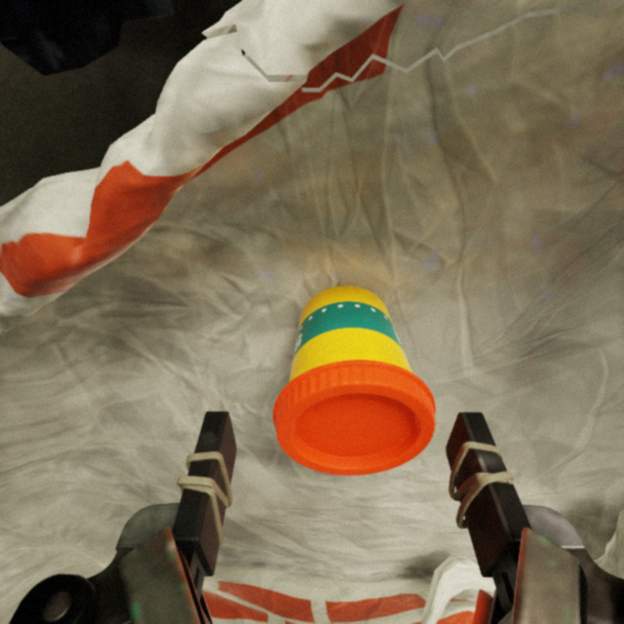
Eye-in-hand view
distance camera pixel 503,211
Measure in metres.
That's 0.132 m.

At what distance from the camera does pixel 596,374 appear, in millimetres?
Maybe 183 mm.

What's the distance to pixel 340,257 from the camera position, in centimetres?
Depth: 14.4 cm.

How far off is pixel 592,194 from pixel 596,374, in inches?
I'd say 3.8 in.

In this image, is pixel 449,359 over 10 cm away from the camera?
Yes

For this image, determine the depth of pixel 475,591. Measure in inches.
11.0 in or so.

